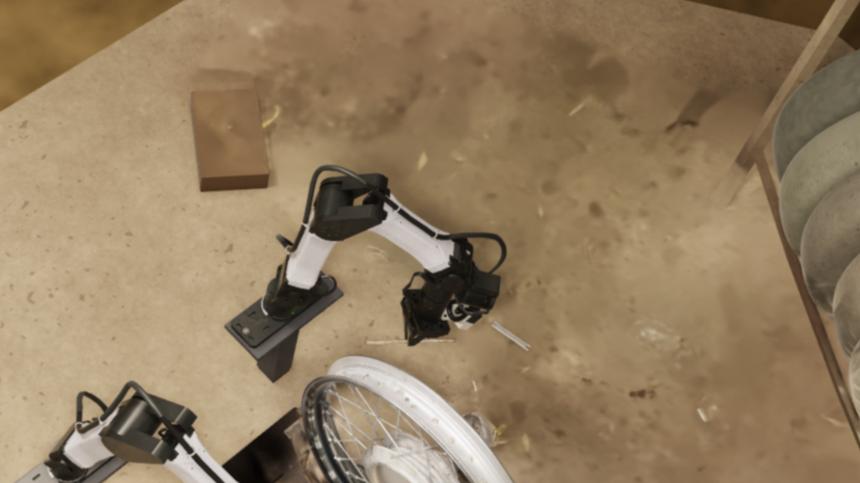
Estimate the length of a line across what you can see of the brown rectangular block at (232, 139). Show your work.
Physical span ≈ 15.3 cm
Edge pixels: (194, 144), (263, 136)
Apparent span = √((263 - 194)² + (144 - 136)²) = 69 px
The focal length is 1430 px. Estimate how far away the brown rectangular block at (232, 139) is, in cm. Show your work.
Depth = focal length × physical span / apparent span = 1430 × 15.3 / 69 = 317.1 cm
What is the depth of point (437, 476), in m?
2.354
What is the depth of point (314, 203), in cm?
245.1
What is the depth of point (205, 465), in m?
2.151
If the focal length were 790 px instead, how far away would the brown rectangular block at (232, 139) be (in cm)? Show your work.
Depth = focal length × physical span / apparent span = 790 × 15.3 / 69 = 175.2 cm
